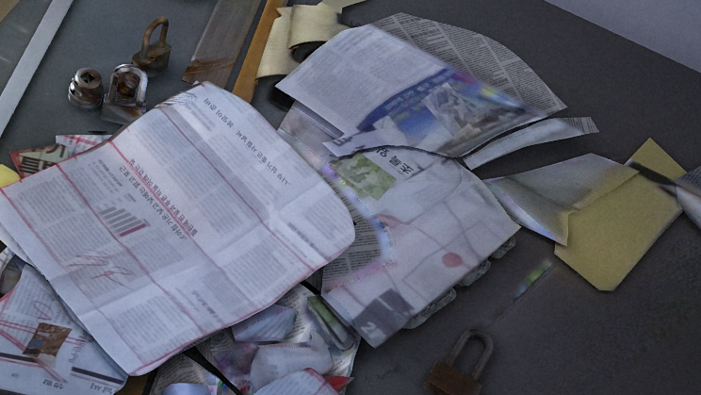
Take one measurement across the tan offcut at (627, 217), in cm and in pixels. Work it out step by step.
Physical span ≈ 8.7 cm
Opposite edges: (602, 196), (654, 241)
Span in the image = √((654 - 602)² + (241 - 196)²) = 69 px
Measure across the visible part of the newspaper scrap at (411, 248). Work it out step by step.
Physical span ≈ 11.9 cm
Opposite edges: (386, 217), (446, 291)
Span in the image = √((446 - 386)² + (291 - 217)²) = 95 px
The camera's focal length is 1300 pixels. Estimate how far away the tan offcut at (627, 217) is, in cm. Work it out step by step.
Distance = focal length · physical span / span in the image = 1300 · 8.7 / 69 = 163.9 cm
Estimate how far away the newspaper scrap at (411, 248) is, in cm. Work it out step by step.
Distance = focal length · physical span / span in the image = 1300 · 11.9 / 95 = 162.8 cm
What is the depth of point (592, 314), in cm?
159.1
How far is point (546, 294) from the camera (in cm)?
159.6
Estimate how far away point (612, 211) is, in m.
1.681
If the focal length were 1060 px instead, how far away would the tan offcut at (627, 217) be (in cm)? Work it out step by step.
Distance = focal length · physical span / span in the image = 1060 · 8.7 / 69 = 133.7 cm
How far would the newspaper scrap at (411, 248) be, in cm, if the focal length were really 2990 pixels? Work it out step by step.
Distance = focal length · physical span / span in the image = 2990 · 11.9 / 95 = 374.5 cm
